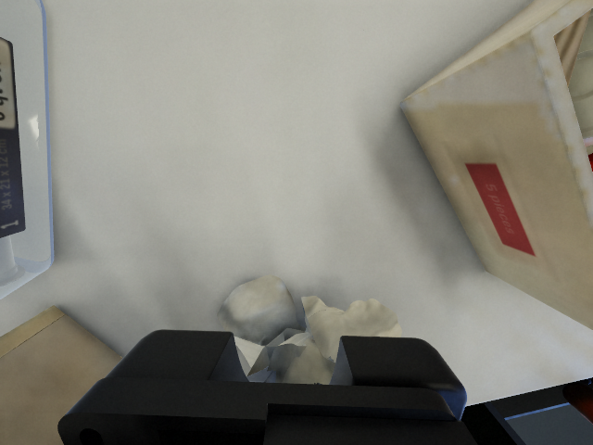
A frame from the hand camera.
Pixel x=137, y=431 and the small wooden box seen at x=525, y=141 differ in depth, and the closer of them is pixel x=137, y=431.
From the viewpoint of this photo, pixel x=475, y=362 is 166 mm away.
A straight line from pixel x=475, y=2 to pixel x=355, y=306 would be 162 mm long.
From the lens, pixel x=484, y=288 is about 145 mm away.
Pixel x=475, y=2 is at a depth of 96 mm.
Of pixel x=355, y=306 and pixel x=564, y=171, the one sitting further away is pixel x=355, y=306.
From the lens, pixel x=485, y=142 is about 77 mm away.
